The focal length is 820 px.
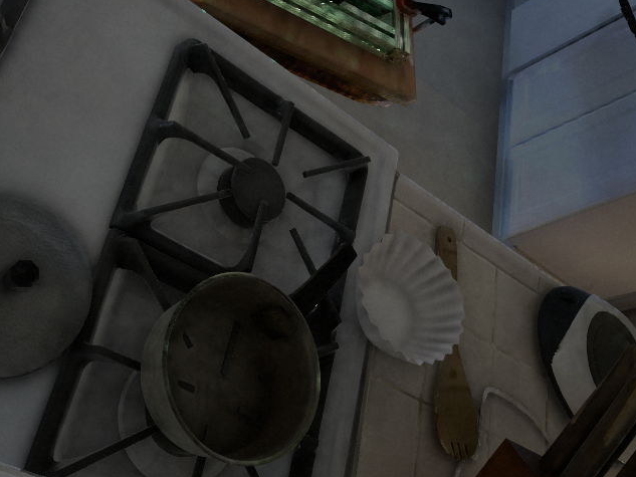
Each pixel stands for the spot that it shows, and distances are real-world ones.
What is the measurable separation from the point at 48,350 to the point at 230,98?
312 mm

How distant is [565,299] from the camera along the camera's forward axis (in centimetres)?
109.1

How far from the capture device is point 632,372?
2.349 ft

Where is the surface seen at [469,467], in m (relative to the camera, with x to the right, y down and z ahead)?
(0.169, 0.256, 0.922)

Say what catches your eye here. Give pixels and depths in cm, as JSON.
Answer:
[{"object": "saucepan", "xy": [219, 300], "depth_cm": 73.5}, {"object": "knife", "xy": [612, 421], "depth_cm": 68.5}, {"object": "metal pot lid", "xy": [2, 292], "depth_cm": 61.9}]

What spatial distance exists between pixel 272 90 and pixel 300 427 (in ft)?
1.24

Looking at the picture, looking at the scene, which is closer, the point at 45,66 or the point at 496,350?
the point at 45,66

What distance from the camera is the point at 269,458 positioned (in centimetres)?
66.9

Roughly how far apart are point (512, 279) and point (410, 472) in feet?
1.11

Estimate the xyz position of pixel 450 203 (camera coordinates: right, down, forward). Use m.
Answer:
(0.420, -0.111, 2.606)

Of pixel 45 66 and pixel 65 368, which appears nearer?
pixel 65 368

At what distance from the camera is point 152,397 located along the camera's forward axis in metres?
0.65

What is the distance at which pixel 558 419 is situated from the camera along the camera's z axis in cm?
105.9

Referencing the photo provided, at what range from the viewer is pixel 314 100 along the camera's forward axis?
93.5 centimetres

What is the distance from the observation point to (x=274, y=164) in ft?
2.74

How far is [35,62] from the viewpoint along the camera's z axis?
0.72m

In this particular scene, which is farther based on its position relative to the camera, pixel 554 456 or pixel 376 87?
pixel 376 87

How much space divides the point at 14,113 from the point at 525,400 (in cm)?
68.6
